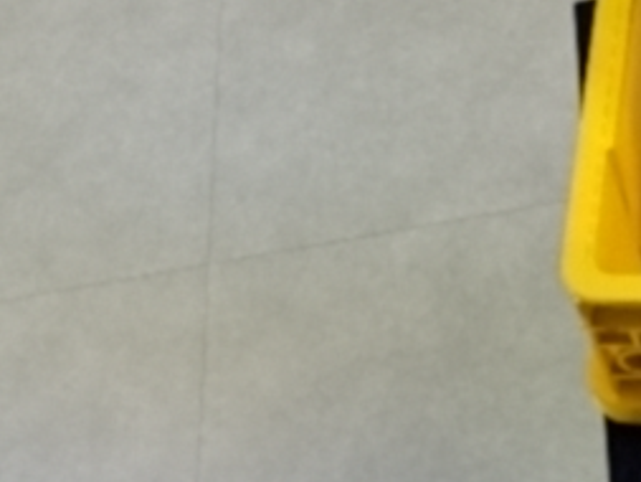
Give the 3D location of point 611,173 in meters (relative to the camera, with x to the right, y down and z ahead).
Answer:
(0.125, -0.029, 0.692)

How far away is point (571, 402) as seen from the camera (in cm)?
159.1

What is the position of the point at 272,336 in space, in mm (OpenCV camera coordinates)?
(-53, 104, 1748)

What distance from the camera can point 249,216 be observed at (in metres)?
1.843

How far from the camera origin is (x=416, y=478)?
5.263ft

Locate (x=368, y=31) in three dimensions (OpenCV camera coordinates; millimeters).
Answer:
(58, -250, 1925)

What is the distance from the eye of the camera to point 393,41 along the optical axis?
1.904 meters

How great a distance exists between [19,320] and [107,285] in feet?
0.380

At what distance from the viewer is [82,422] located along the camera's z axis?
177.4cm

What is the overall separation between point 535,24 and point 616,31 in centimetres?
115.2

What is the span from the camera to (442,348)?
167.0cm

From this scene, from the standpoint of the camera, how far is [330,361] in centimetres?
170.7

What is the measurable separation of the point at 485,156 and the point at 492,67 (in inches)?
4.76

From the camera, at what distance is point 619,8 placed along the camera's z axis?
71.7 cm

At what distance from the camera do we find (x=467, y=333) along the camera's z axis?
166.9 cm
